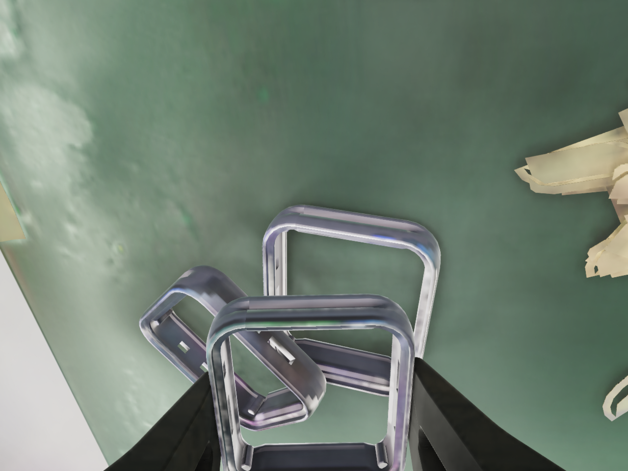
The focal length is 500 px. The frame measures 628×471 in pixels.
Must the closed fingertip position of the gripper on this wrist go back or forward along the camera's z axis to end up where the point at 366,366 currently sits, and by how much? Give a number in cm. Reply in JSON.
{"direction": "forward", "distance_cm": 2.4}

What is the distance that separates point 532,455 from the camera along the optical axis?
0.068 m

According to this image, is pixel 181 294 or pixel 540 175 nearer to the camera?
pixel 540 175

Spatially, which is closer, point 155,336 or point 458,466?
point 458,466

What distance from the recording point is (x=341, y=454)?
121 millimetres

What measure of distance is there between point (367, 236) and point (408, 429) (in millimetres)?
43

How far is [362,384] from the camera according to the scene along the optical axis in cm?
13.4

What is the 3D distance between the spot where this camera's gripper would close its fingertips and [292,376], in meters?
0.012

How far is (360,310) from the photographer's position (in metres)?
0.096

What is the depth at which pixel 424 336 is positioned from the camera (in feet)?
0.390

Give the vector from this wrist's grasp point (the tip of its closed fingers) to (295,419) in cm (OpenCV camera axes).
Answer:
(-0.5, 1.5, 2.0)

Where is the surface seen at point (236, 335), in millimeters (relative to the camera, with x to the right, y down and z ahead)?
(-19, 24, 120)

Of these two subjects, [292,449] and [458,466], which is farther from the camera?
[292,449]

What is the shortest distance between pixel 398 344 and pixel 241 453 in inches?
1.91

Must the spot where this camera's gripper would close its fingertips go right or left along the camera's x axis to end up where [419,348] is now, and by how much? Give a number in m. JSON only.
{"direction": "right", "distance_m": 0.026}

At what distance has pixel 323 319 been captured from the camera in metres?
0.095

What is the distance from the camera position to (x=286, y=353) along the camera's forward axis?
0.416 feet

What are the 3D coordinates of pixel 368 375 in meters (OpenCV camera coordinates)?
(0.015, 0.038, 0.134)

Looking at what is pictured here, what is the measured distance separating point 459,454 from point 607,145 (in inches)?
2.53

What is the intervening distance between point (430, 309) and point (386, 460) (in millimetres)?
37

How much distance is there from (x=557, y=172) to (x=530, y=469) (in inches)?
2.36

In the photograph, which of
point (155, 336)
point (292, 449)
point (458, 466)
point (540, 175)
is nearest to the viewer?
point (458, 466)

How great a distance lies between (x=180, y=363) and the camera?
0.150 metres

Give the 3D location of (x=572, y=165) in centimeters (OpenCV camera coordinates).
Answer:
(5.2, -1.4, 9.9)

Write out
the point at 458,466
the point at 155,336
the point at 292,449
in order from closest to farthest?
1. the point at 458,466
2. the point at 292,449
3. the point at 155,336

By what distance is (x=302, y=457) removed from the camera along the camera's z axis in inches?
4.74
